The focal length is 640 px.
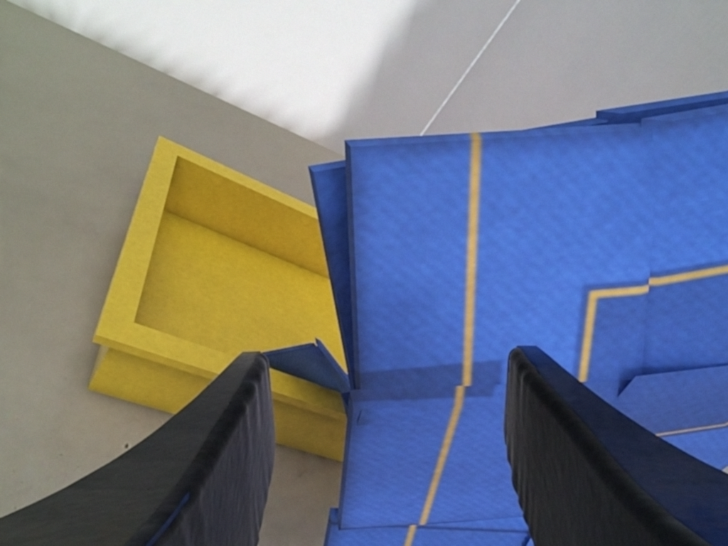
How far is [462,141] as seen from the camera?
0.147 metres

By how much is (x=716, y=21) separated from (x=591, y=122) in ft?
2.033

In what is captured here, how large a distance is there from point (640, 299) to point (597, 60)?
70.5cm

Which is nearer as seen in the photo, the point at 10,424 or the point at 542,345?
the point at 542,345

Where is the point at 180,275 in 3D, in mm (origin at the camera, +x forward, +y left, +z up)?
(625, 180, -2)

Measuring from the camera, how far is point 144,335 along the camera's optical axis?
0.453 meters

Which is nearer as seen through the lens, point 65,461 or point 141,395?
point 65,461

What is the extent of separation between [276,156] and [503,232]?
810 mm

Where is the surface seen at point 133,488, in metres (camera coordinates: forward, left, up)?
(0.071, 0.026, -0.024)

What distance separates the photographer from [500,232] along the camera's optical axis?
0.157 metres

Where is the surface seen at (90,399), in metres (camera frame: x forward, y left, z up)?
(0.478, 0.205, -0.095)

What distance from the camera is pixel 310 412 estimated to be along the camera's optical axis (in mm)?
525

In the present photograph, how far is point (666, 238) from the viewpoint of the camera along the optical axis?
163 millimetres

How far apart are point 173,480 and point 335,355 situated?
0.600 meters

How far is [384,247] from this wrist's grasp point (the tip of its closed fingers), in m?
0.044

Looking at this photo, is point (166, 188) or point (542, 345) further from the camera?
point (166, 188)

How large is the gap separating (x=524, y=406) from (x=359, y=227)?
0.209 feet

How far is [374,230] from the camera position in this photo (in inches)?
6.03

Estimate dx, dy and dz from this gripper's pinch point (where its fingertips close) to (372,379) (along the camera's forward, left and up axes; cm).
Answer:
(4.8, 0.3, -0.6)

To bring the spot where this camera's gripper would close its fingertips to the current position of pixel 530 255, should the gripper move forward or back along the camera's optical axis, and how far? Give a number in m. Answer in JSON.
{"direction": "forward", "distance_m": 0.039}

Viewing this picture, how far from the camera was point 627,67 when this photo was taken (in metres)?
0.741

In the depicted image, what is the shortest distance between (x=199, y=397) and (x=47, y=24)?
2.990 ft

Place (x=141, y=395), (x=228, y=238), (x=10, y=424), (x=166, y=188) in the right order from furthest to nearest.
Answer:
(x=228, y=238) > (x=166, y=188) > (x=141, y=395) > (x=10, y=424)

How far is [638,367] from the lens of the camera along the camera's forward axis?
181 millimetres

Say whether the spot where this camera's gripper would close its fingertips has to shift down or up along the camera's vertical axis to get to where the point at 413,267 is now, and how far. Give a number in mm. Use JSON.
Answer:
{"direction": "up", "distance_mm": 24}

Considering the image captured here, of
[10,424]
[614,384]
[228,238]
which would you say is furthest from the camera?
[228,238]

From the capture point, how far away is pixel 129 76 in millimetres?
864
